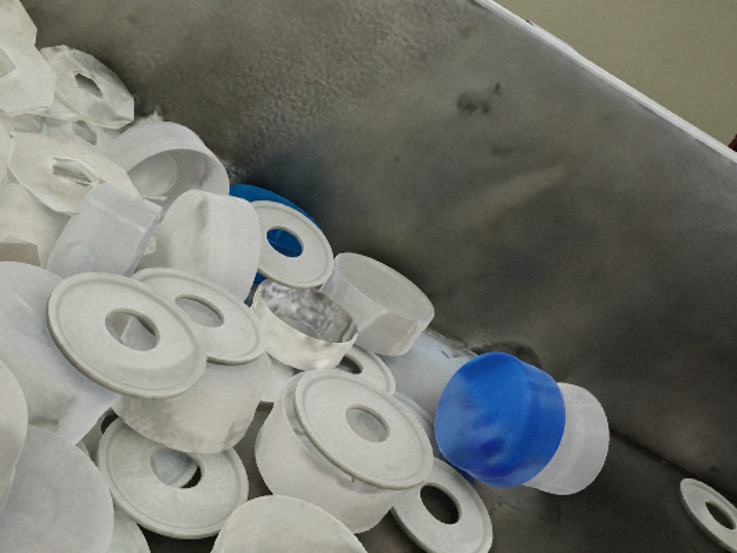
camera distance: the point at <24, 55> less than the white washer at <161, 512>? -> No.
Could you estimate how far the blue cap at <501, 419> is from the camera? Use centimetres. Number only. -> 33.5
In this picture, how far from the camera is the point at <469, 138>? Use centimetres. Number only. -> 41.3
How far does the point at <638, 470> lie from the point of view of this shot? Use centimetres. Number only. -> 46.2
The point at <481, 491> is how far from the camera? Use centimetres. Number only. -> 35.9
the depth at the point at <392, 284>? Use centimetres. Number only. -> 44.2
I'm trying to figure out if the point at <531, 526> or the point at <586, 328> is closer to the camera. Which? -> point at <531, 526>
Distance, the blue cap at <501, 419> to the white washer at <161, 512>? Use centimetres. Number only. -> 15.3
